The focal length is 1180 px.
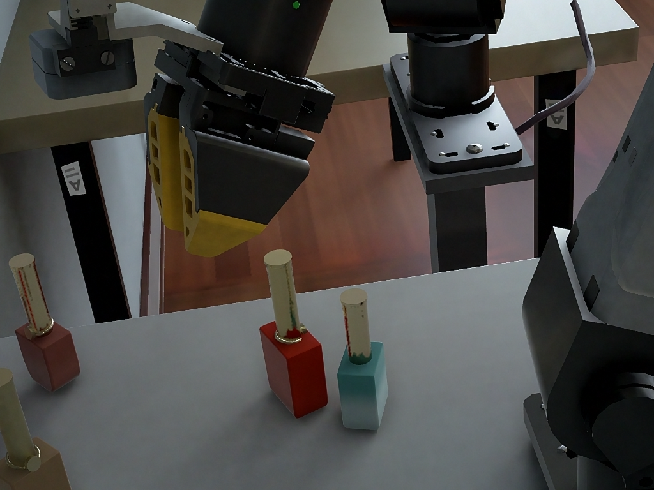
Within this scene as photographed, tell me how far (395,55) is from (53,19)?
1.684ft

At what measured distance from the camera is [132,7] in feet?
1.81

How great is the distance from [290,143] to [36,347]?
0.23 metres

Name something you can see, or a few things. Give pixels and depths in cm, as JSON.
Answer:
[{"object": "dusty pink polish bottle", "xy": [40, 361], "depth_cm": 69.4}, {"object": "turquoise polish bottle", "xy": [366, 413], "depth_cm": 64.4}, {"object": "red polish bottle", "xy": [292, 376], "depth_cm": 64.8}]

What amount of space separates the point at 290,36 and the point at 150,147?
10.5 centimetres

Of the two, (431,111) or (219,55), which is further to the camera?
(431,111)

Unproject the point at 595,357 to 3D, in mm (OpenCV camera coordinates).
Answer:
(103, 43, 452)

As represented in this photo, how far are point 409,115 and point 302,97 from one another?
0.41 m

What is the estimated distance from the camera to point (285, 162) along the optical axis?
0.55 m

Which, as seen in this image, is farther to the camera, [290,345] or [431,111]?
[431,111]

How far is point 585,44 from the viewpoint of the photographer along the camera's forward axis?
3.180 feet

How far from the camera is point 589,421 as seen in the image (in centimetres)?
45.8

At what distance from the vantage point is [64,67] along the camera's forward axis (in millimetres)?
509

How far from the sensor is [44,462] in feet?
1.96

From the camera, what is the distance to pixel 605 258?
17.42 inches

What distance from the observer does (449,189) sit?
0.86 meters

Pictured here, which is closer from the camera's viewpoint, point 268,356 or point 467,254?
point 268,356

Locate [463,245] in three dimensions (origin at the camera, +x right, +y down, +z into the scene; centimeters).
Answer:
(11.4, 0.0, 98.5)
